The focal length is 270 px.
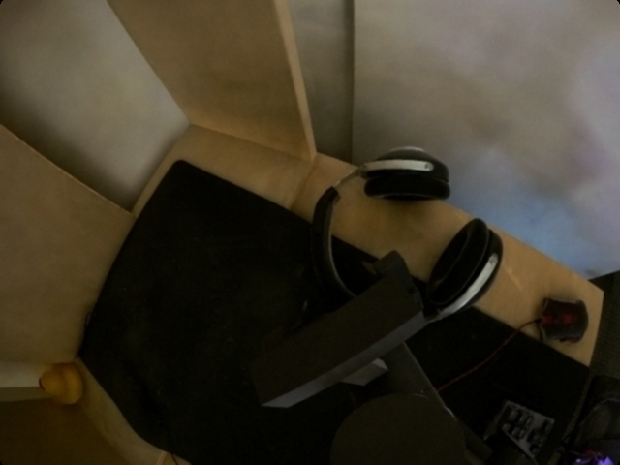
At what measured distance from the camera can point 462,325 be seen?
0.285 metres

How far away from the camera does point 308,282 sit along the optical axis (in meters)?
0.326

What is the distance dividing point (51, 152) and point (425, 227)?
52.9cm

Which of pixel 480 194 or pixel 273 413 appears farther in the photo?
pixel 480 194

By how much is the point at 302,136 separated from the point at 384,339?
0.875 feet

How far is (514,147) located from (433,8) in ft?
1.291

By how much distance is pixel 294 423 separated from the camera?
0.889 feet

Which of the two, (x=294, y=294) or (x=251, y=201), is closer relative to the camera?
(x=294, y=294)

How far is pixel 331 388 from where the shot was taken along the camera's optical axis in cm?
28.2

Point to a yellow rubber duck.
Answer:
(65,378)

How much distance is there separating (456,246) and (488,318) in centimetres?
11.2

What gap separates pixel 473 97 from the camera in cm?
46.2

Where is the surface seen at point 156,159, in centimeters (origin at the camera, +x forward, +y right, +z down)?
(42.7, -28.7, -13.7)

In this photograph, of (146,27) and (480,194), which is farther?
(480,194)

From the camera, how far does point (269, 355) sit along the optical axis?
0.416 ft

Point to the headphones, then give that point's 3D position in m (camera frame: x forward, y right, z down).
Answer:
(417, 167), at (0.250, 0.109, -0.067)

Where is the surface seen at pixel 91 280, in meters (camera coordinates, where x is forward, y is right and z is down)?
(0.316, -0.346, 0.076)

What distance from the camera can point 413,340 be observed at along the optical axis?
0.947 ft

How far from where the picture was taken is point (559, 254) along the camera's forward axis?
0.716 meters
